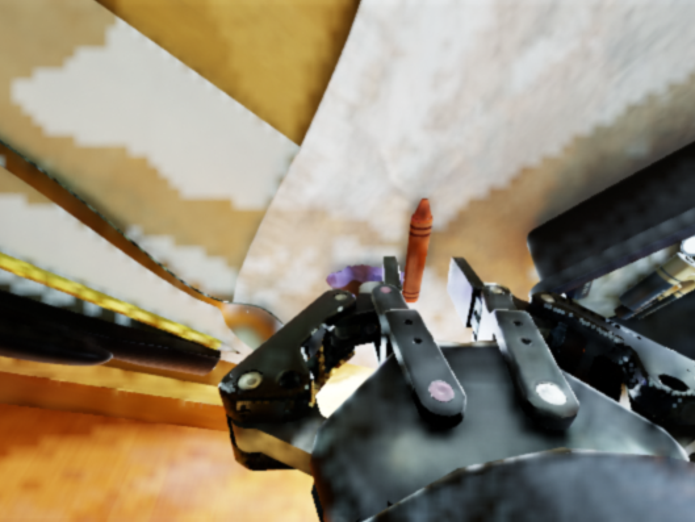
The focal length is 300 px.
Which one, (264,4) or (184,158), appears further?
(184,158)

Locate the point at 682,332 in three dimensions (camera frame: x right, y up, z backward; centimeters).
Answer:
(24.7, -5.2, -19.7)

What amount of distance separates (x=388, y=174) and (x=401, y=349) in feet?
0.311

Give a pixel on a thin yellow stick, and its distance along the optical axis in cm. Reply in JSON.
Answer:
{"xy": [109, 301], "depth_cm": 21.6}

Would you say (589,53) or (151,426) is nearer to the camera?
(589,53)

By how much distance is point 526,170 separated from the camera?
144 millimetres

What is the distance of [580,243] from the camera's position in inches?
5.42

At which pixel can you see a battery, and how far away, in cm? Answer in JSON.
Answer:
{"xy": [682, 268], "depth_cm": 17.1}

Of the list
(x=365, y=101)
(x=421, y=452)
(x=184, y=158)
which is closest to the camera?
(x=421, y=452)

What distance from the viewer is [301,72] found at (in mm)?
122

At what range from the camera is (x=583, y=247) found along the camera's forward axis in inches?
5.31

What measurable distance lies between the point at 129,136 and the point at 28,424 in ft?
1.077

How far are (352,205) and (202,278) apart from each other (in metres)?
0.115

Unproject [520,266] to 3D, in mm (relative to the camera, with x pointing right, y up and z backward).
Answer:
(119, -3, -194)

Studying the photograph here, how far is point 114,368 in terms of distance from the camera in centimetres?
29.8

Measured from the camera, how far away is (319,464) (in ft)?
0.206

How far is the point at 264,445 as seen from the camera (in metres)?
0.078

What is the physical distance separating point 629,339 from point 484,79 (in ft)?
0.356

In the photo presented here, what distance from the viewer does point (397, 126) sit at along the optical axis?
0.131 metres

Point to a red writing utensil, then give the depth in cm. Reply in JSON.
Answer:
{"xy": [410, 291], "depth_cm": 20.1}
